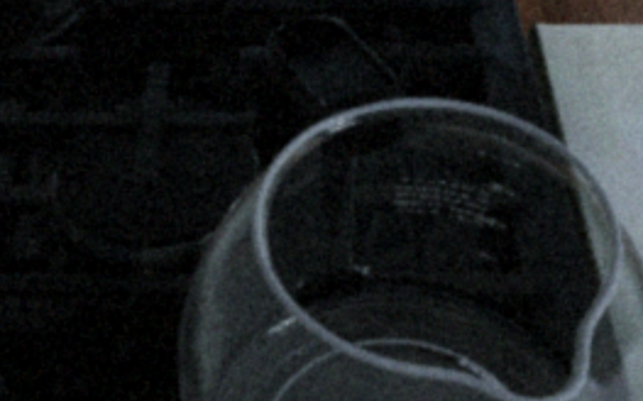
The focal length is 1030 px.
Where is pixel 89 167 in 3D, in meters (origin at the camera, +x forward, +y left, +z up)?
(0.528, 0.121, 0.017)

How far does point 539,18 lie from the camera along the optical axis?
6.867ft

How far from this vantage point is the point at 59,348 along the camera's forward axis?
0.487m

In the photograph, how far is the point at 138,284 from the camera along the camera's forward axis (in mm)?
437

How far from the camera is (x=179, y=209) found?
51.0cm

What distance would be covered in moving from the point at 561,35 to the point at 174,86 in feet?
0.760

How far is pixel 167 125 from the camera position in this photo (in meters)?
0.503

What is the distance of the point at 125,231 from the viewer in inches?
19.69

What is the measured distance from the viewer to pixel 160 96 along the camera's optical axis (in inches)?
20.32

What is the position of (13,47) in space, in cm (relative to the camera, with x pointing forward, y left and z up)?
(36.6, 11.2, 5.6)

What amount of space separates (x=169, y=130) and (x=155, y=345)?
0.105 metres

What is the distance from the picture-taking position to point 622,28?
618mm
